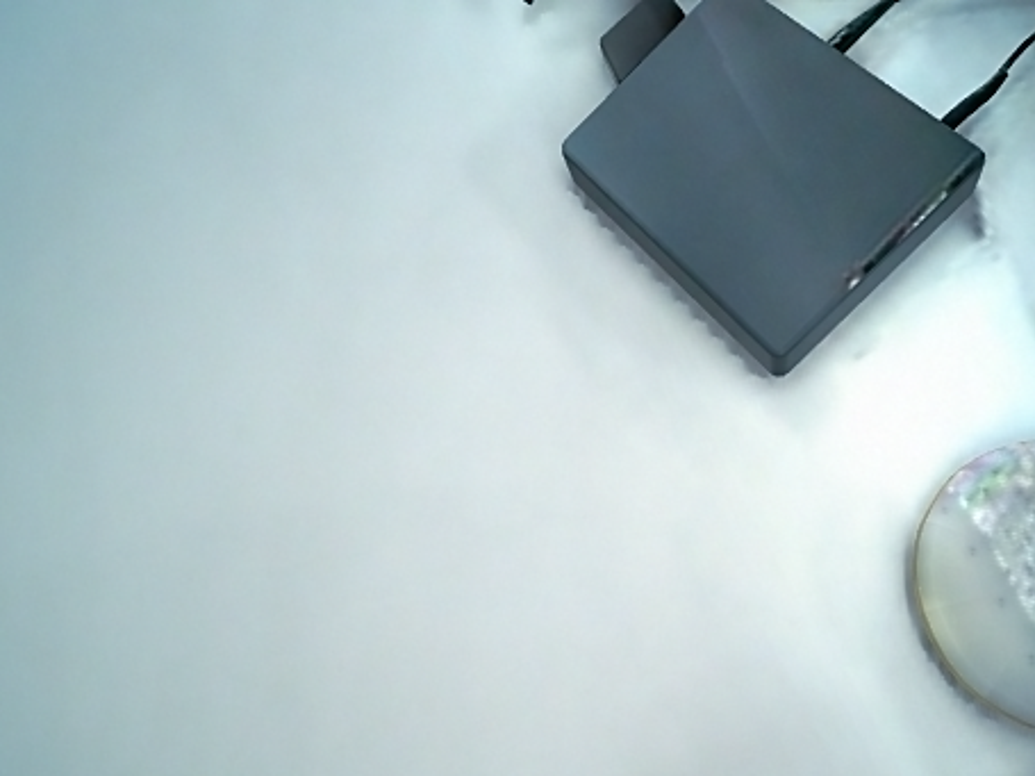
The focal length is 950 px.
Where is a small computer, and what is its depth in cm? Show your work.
Position in the image: (756, 174)
Endpoints: (656, 48), (888, 275)
Size in pixels = sqrt((888 - 656)^2 + (275 - 48)^2) = 325 px
Real size: about 15.0 cm
Distance = focal length * real size / size in pixels = 950 * 15.0 / 325 = 43.8 cm
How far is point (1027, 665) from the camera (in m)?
0.36
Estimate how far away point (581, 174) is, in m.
0.43
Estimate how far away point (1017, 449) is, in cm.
37.8
